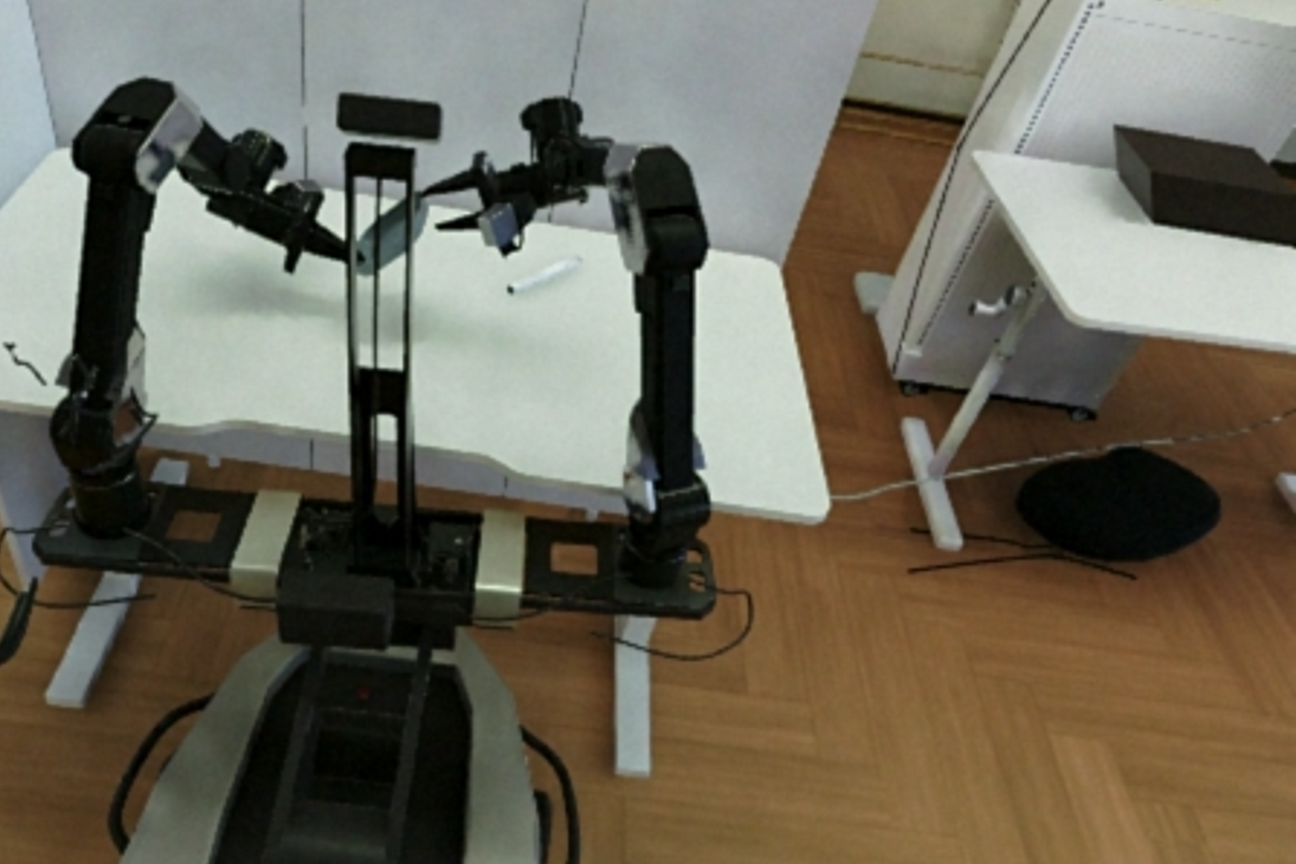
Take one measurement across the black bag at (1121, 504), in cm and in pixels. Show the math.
Actual span ≈ 48.1 cm
Edge pixels: (1015, 504), (1219, 504)
Span in pixels = 1219 − 1015 = 204 px
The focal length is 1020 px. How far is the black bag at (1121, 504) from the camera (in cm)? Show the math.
Distance from the camera = focal length × actual span ÷ span in pixels = 1020 × 48.1 ÷ 204 = 240.5 cm
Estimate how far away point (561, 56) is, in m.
1.50
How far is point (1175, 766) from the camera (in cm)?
193.6
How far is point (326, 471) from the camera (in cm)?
211.2
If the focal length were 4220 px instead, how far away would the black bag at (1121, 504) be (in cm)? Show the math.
Distance from the camera = focal length × actual span ÷ span in pixels = 4220 × 48.1 ÷ 204 = 995.0 cm
